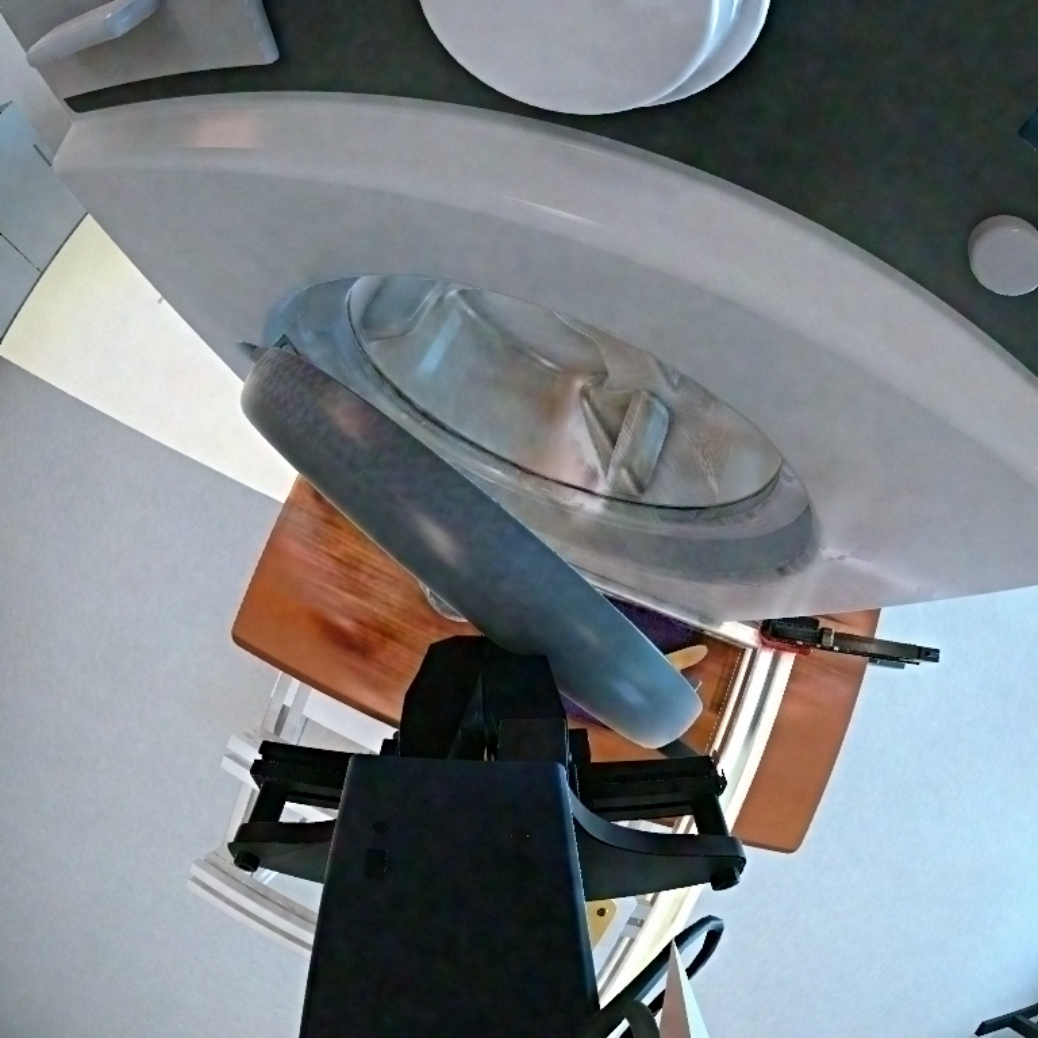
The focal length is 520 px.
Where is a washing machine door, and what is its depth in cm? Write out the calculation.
Position in the image: (287, 392)
Edges: (443, 601), (514, 516)
Size in the image = √((514 − 443)² + (601 − 516)²) = 111 px
Real size ≈ 2.6 cm
Depth = focal length × real size ÷ size in the image = 520 × 2.6 ÷ 111 = 12.2 cm
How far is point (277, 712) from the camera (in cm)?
44.0
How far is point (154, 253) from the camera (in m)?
0.147
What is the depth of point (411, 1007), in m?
0.031
